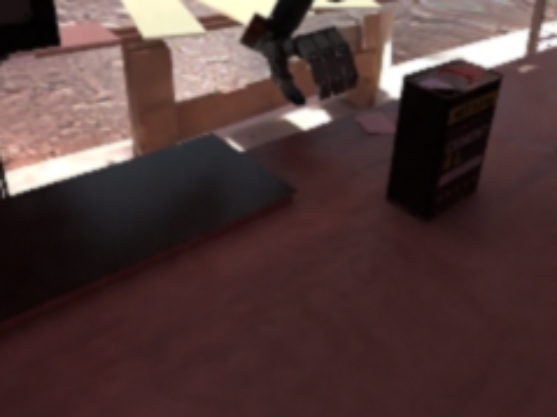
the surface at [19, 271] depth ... 86.2 centimeters
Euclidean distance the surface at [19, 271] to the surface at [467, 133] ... 66.0 centimeters
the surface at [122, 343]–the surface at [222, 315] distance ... 11.7 centimeters
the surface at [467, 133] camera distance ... 89.3 centimeters
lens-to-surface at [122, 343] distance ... 77.7 centimeters
